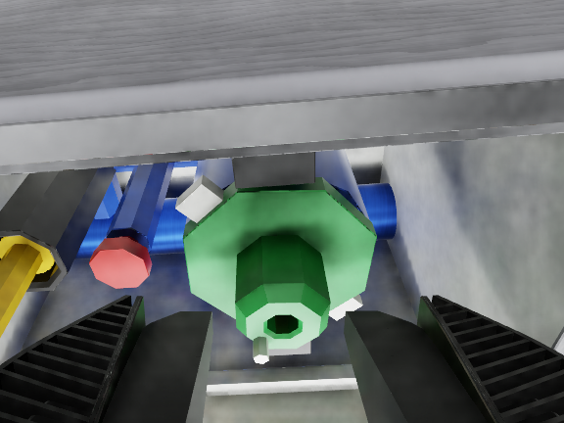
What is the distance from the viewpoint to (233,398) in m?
0.16

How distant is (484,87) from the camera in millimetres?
52

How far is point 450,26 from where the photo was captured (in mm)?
75

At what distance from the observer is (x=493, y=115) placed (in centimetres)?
5.5

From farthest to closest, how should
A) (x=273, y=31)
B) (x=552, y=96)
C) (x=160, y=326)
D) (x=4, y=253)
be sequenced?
(x=4, y=253)
(x=160, y=326)
(x=273, y=31)
(x=552, y=96)

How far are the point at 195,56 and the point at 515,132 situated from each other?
5.1 centimetres

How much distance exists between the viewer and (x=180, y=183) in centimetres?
23.1

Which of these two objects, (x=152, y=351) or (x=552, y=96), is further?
(x=152, y=351)

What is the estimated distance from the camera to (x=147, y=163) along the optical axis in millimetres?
62

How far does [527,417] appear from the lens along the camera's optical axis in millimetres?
71

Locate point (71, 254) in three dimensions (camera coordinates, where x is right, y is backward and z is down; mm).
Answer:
(-75, -146, 15)

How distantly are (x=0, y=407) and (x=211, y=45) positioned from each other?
0.241ft

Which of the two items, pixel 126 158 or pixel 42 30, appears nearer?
pixel 126 158

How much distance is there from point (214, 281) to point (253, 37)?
8.1 cm

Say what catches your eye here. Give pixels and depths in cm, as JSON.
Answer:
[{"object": "green flanged fitting", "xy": [280, 295], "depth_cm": 10.9}]

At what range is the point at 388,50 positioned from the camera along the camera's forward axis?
0.07 m

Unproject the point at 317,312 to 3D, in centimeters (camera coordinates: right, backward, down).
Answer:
(0.9, -11.2, 2.7)

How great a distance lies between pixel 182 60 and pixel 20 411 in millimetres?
65
